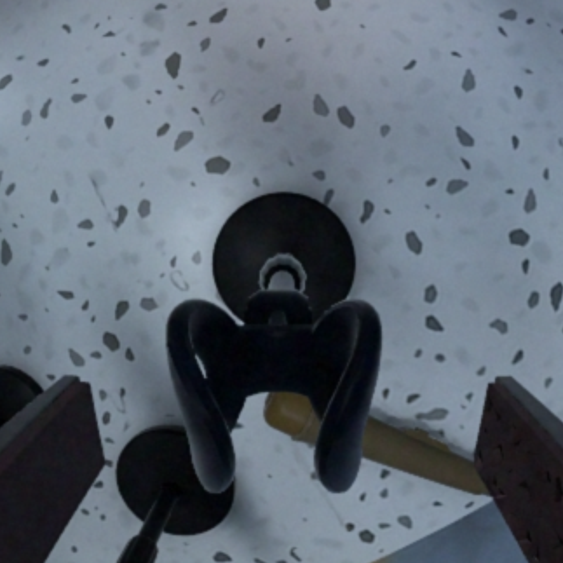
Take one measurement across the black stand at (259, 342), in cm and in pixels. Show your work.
True span ≈ 3.4 cm
Edges: (165, 342), (381, 342)
Apparent span = 381 − 165 = 216 px
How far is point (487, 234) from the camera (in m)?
0.366
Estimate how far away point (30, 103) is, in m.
0.345
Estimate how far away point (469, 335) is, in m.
0.382
